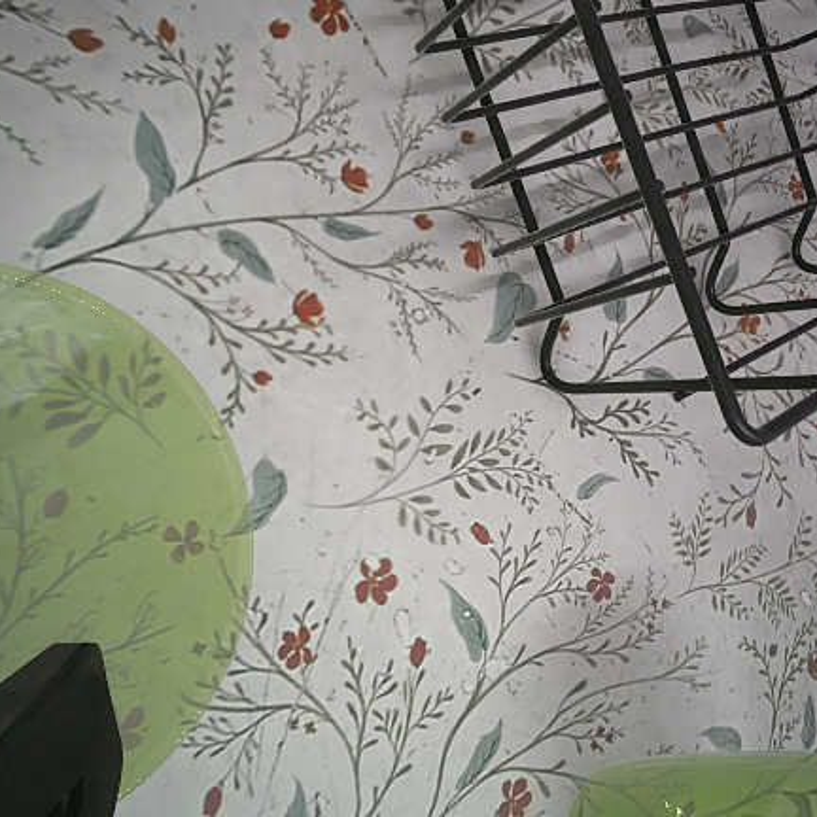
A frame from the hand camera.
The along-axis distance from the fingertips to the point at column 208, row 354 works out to 8.3 in.
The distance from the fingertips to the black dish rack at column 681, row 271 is 7.7 in.
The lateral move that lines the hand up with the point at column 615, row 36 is 2.2 in right.
